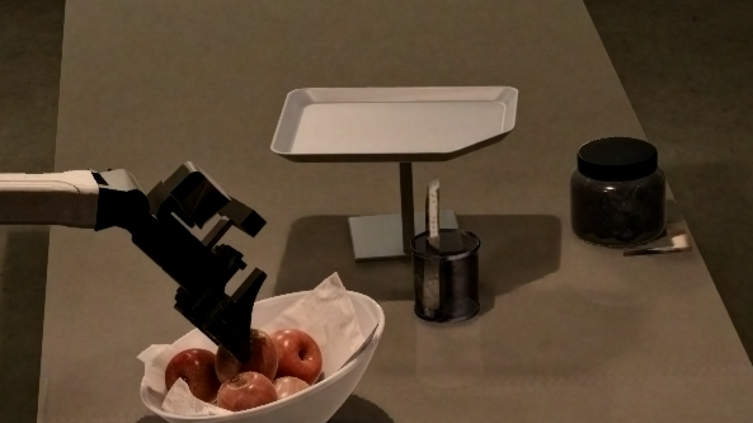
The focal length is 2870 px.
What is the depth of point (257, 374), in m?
3.52
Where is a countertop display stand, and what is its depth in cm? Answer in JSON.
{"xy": [335, 123], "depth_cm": 399.8}
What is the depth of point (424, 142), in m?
3.92
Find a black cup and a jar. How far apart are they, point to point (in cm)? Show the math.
Black cup: pixel (459, 276), depth ≈ 390.3 cm
Jar: pixel (620, 178), depth ≈ 410.1 cm
Difference across the image ≈ 27.3 cm
Depth difference = 410.1 - 390.3 = 19.8 cm
Straight-line distance = √(difference across the image² + depth difference²) = √(27.3² + 19.8²) = 33.7 cm
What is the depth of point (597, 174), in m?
4.11
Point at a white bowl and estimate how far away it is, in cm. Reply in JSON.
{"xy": [307, 412], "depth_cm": 348.3}
